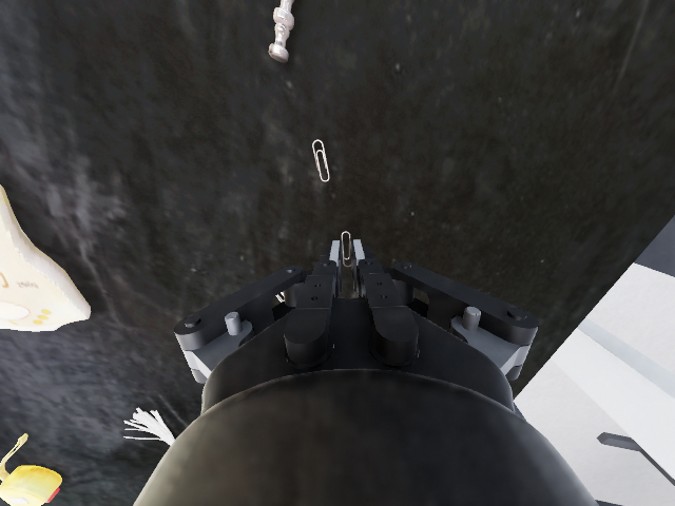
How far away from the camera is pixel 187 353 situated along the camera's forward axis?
77 millimetres

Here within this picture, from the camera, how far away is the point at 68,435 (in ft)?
1.070

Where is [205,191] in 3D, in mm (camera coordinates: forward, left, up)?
(173, 106, 50)

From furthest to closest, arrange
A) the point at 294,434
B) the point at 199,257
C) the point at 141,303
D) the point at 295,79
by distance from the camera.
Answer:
1. the point at 141,303
2. the point at 199,257
3. the point at 295,79
4. the point at 294,434

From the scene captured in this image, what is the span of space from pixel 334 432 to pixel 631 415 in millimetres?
538

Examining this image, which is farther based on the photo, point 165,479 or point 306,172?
point 306,172

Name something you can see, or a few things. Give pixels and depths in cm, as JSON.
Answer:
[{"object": "bookmark", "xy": [141, 415], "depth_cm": 28.9}, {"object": "yellow tape measure", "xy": [22, 479], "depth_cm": 34.3}]

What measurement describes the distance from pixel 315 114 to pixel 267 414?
169 millimetres

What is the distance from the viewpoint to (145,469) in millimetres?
356

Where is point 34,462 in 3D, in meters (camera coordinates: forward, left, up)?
(0.363, 0.511, -0.353)

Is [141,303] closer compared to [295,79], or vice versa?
[295,79]

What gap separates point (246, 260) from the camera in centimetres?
19.6

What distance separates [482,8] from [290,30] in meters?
0.113

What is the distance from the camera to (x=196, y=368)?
3.12 inches

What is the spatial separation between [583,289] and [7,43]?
1.545 feet

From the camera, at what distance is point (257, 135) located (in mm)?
156

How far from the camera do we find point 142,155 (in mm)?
165

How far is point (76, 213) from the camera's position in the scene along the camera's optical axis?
0.609 ft
